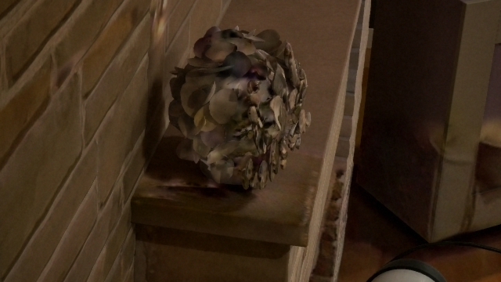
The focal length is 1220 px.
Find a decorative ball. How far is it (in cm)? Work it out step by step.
Location: (248, 101)
Edge pixels: (238, 184), (241, 30)
Span in the image = sqrt((241 - 238)^2 + (184 - 30)^2) = 154 px
Actual span ≈ 22.4 cm
Distance from the camera = focal length * actual span / span in the image = 1220 * 22.4 / 154 = 177.5 cm
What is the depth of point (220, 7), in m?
2.33
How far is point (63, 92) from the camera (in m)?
1.30
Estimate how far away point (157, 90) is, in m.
1.82
